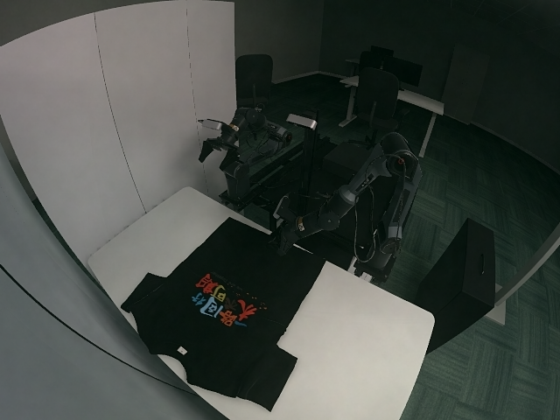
### Tell me how far into the scene pixel x=361, y=157 sits, measured from the camera. Round it.
Roughly 124 cm

### Check if pixel x=263, y=164 is closer to camera than pixel x=174, y=128. Reply YES or NO.
NO

### I want to know how far pixel x=172, y=189 is from the camera. Round it.
Roughly 116 cm

### Pixel x=187, y=304 — depth? Round it.
Roughly 70 cm

### Determine the distance from pixel x=353, y=320 to pixel x=187, y=304. Round it.
Roughly 51 cm

### How far away does pixel x=353, y=320 sit from the point where this was shot? Round it.
Roughly 69 cm

### Please give distance of pixel x=172, y=189 from pixel x=66, y=367. Round it.
Roughly 106 cm

